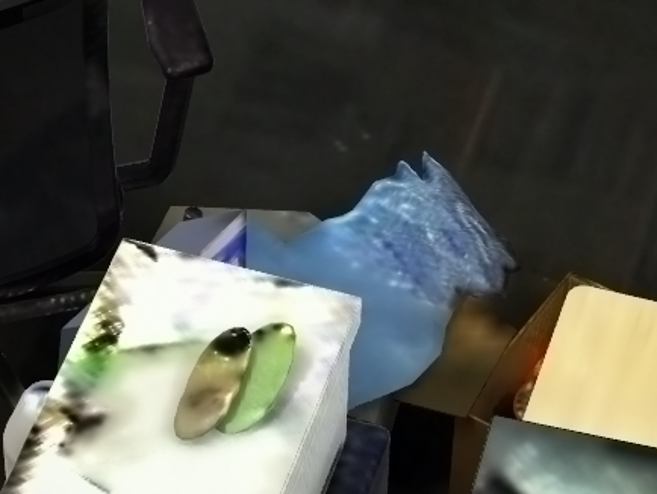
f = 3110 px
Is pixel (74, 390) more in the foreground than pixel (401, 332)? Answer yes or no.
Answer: Yes.
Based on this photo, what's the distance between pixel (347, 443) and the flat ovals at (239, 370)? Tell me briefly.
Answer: Roughly 32 centimetres in a straight line.
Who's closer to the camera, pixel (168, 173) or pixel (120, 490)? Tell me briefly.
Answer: Pixel (120, 490).
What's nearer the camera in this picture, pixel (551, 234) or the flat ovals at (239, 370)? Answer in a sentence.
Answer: The flat ovals at (239, 370) sit closer.
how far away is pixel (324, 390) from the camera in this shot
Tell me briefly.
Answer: Depth: 343 centimetres.
